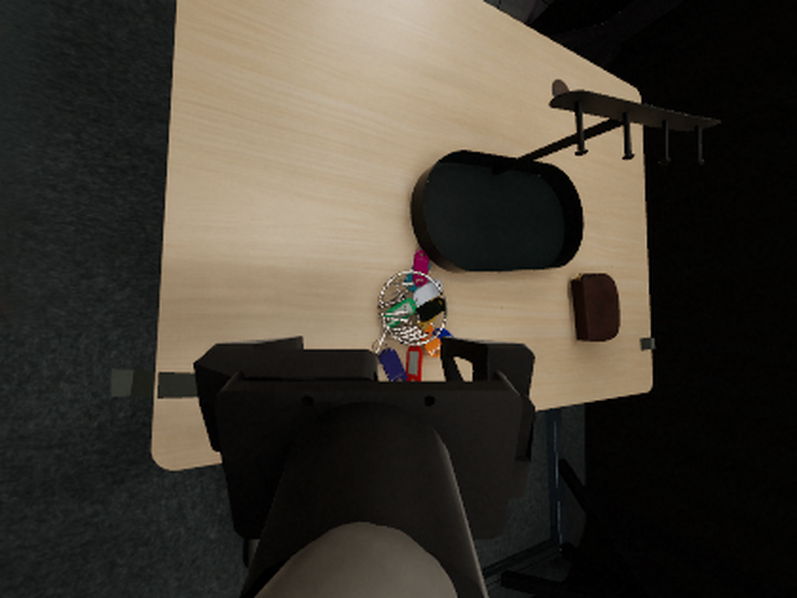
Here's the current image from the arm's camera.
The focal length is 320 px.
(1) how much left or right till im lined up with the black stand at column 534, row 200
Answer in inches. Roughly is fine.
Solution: The horizontal offset in the image from the tool tip to the black stand at column 534, row 200 is 10 inches to the right.
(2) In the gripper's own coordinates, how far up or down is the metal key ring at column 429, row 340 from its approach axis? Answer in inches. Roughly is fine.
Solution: In the gripper frame, the vertical correction needed to align with the metal key ring at column 429, row 340 is 3 inches down.
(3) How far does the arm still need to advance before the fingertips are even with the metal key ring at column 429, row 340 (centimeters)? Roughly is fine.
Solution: In the pointing direction, the distance still to close between the jaws and the metal key ring at column 429, row 340 is 16 centimeters.
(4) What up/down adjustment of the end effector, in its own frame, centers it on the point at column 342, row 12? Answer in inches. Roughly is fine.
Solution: In the gripper's own frame, the vertical correction needed to align with the point at column 342, row 12 is 12 inches up.
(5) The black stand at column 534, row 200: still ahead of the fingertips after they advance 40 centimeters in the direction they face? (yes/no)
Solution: No.
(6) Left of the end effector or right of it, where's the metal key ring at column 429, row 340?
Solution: With the gripper as reference, the metal key ring at column 429, row 340 sits to the right.
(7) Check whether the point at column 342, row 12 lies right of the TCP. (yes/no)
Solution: No.
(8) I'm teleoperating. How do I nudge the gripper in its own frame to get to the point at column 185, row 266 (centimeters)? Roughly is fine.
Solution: In the end effector's own frame, reaching the point at column 185, row 266 takes a move of 17 centimeters to the left, 3 centimeters up and 9 centimeters forward.
